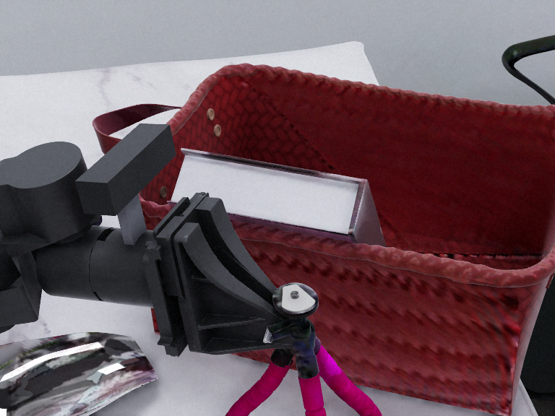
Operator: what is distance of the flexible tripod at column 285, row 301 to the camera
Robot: 66.4 cm
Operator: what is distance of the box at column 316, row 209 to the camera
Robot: 74.8 cm
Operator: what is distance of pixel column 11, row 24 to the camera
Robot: 209.8 cm
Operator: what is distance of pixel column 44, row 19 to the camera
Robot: 210.2 cm
